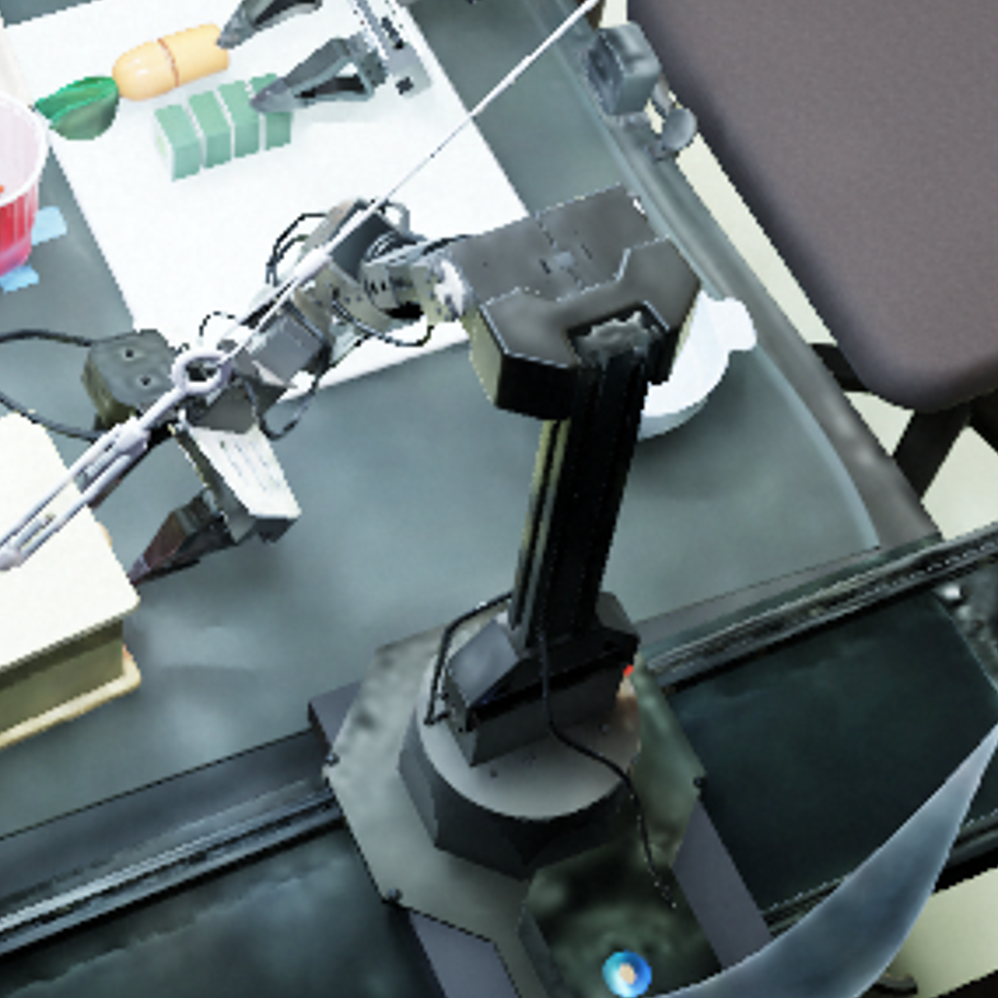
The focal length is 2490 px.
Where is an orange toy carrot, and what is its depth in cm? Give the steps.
Location: (141, 82)
Edge pixels: (49, 128), (170, 63)
Size in pixels = √((170 − 49)² + (128 − 63)²) = 137 px
True size ≈ 9.4 cm
Depth = focal length × true size / size in pixels = 2490 × 9.4 / 137 = 170.8 cm
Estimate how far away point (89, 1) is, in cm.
178.9
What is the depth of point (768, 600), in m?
1.553
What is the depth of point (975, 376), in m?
1.865
